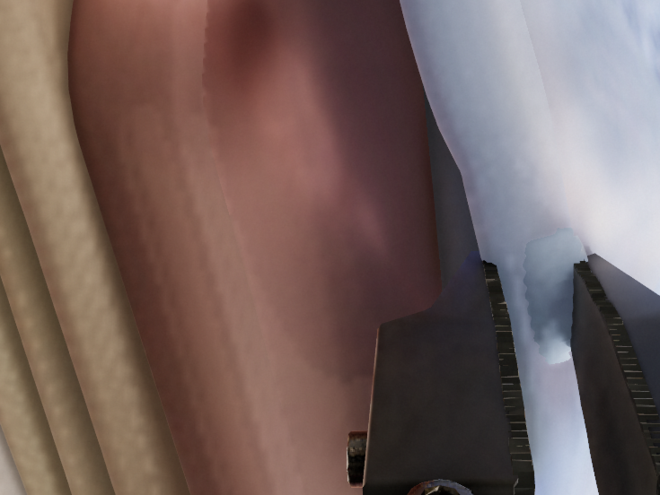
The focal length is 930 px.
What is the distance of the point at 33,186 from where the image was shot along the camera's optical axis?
0.393 feet

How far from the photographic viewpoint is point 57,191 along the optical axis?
12.0cm

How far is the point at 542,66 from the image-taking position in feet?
0.372

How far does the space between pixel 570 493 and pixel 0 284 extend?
0.294 feet

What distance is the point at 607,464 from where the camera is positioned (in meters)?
0.094

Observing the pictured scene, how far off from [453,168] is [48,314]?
0.222ft

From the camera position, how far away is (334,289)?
140mm

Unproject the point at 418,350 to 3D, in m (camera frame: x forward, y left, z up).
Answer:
(0.091, -0.009, -0.010)

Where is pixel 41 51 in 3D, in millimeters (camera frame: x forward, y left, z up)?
(112, 34, 23)

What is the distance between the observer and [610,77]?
127 millimetres

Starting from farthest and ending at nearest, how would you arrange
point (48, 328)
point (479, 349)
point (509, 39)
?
point (48, 328) → point (509, 39) → point (479, 349)

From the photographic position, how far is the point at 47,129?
0.116 m

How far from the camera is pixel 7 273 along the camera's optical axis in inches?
5.31

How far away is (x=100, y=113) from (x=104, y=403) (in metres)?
0.045

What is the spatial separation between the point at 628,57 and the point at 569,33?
0.019 metres

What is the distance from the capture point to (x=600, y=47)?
0.417 feet

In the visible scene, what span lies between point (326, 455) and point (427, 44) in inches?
2.58

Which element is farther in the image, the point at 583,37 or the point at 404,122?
the point at 404,122

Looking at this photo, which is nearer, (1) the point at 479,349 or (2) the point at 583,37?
(1) the point at 479,349

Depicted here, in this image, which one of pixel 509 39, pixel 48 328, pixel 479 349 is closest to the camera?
pixel 479 349

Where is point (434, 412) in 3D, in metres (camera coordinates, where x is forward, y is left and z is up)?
(0.081, -0.009, -0.014)

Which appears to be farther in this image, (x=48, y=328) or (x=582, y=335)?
(x=48, y=328)
